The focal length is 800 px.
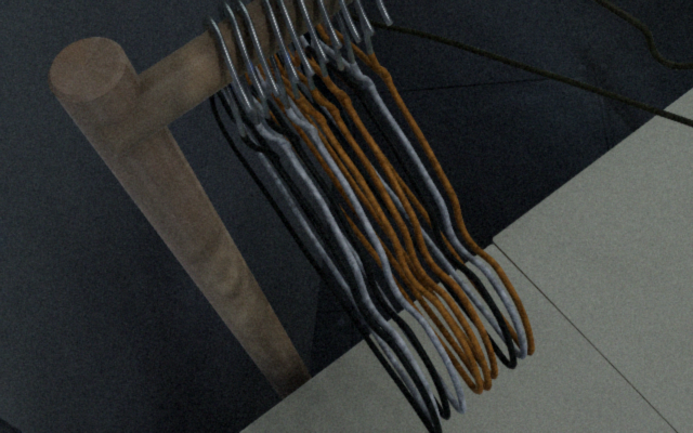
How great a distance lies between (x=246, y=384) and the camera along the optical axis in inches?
43.05

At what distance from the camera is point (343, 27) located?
399 mm

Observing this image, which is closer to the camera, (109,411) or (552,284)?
(552,284)

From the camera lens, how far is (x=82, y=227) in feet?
2.207

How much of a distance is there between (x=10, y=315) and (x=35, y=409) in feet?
0.261

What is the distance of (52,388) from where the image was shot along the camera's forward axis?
2.042 feet

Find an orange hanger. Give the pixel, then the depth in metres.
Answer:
(486, 382), 0.426 metres

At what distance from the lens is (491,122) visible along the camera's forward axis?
1.643 m

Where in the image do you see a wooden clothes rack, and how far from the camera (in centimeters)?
(142, 118), 33.5 centimeters

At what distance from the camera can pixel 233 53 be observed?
1.129 feet

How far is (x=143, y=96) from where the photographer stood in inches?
13.16

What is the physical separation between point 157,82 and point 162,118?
0.015 metres

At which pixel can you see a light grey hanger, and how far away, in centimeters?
(357, 275), 41.6 centimeters

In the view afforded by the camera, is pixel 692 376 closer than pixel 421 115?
Yes

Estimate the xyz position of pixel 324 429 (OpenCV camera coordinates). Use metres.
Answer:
(-0.016, 0.156, 0.585)

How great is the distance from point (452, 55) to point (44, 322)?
1298 millimetres

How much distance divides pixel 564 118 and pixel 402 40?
409 millimetres

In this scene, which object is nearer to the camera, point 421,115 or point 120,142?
point 120,142

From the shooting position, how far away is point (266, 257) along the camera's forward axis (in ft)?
3.896

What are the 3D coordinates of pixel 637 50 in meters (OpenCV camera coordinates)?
(0.611, -0.349, 1.682)
